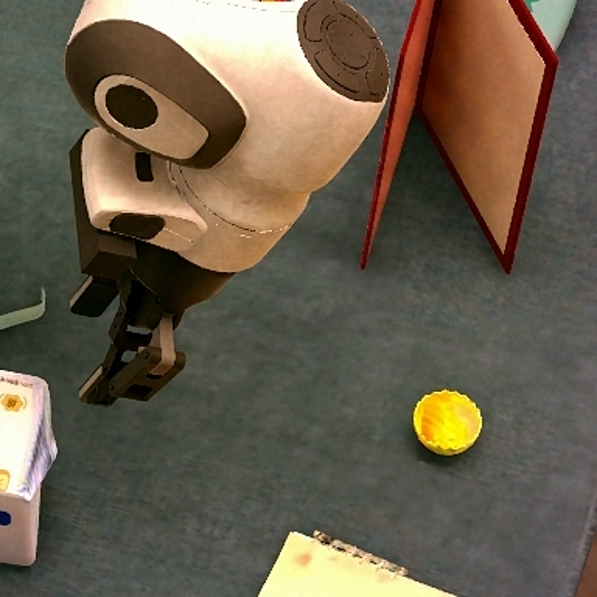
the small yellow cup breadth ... 5 cm.
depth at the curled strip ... 211 cm.
